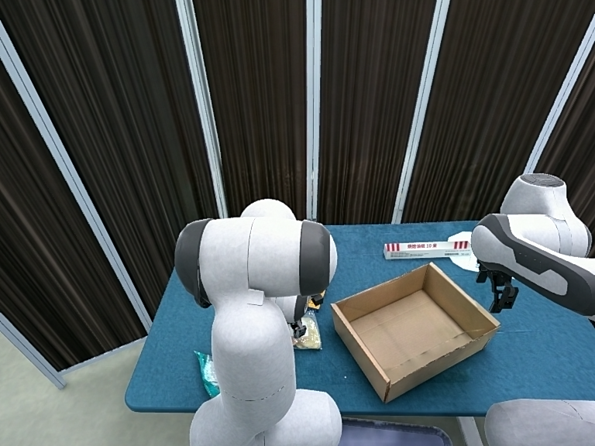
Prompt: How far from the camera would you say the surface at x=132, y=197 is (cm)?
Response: roughly 138 cm

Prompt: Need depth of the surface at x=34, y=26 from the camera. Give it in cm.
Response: roughly 97 cm

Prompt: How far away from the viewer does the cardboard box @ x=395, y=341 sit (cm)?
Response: roughly 110 cm

